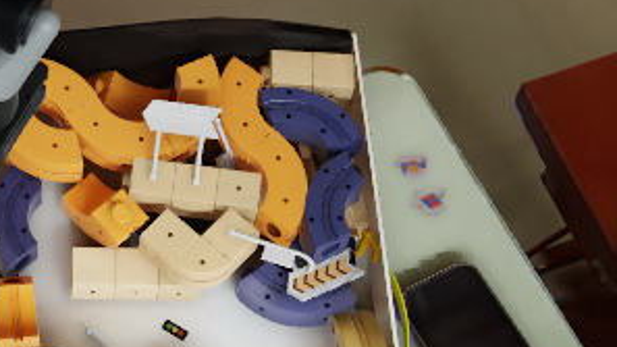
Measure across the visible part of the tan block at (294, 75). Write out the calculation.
True span ≈ 8.1 cm
Edge pixels: (259, 73), (355, 80)
Span in the image = sqrt((355 - 259)^2 + (80 - 73)^2) = 96 px
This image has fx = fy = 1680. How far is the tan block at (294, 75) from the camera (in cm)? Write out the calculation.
Depth = focal length * true span / span in the image = 1680 * 8.1 / 96 = 141.8 cm
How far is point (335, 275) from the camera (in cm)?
137.8
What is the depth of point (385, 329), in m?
1.366
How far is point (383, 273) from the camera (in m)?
1.363
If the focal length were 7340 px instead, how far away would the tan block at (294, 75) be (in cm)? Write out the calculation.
Depth = focal length * true span / span in the image = 7340 * 8.1 / 96 = 619.3 cm
